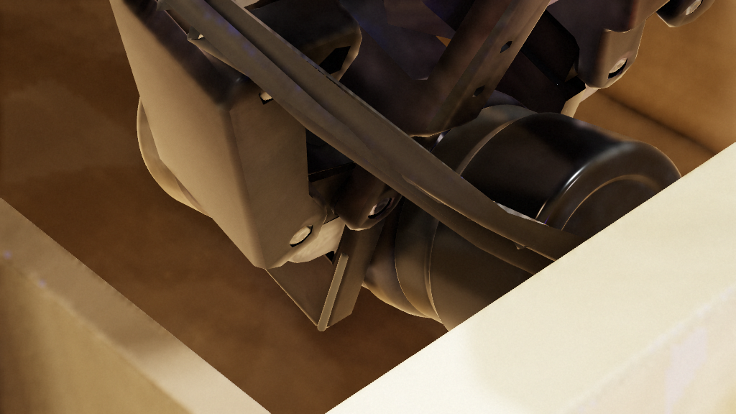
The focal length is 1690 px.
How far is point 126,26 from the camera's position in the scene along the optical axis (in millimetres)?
225

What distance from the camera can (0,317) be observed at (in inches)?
9.58

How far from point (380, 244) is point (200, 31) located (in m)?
0.108

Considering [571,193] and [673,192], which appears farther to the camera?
[571,193]

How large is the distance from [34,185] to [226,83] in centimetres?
17.8

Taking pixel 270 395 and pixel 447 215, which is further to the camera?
pixel 270 395

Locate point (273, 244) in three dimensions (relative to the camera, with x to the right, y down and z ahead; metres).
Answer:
(-0.014, 0.006, 0.253)

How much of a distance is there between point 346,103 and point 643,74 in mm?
190

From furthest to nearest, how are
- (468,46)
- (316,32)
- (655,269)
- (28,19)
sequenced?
1. (28,19)
2. (468,46)
3. (316,32)
4. (655,269)

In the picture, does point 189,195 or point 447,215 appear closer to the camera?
point 447,215

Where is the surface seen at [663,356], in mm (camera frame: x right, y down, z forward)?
(31, 16, 179)

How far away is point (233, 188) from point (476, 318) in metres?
0.062

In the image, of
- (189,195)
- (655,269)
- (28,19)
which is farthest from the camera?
(28,19)

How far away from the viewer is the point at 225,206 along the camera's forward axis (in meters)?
0.247

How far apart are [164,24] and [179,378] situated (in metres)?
0.045

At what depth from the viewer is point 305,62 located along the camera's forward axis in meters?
0.197

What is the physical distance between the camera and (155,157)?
1.120 ft

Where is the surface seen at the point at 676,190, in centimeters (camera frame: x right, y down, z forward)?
(3.6, -0.2, 19.9)

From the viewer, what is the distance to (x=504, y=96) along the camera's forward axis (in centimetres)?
30.4

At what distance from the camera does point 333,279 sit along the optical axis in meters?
0.295

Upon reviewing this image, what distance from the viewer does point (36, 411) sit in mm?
250

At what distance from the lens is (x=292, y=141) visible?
0.758 feet

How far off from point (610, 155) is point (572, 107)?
0.129 feet
